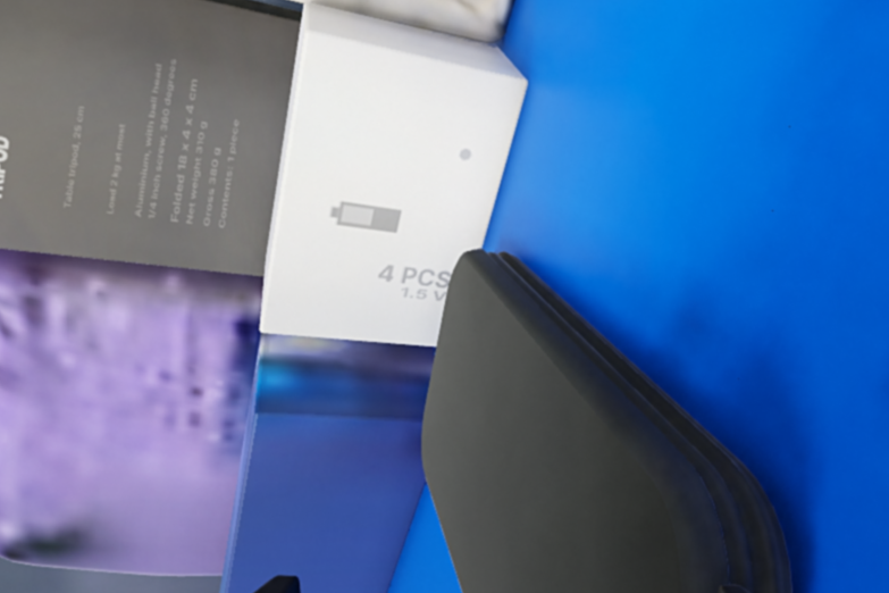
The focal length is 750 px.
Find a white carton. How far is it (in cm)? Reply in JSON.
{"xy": [360, 141], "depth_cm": 30.4}
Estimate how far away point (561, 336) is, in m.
0.204
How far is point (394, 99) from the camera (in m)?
0.300
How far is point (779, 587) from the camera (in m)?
0.131
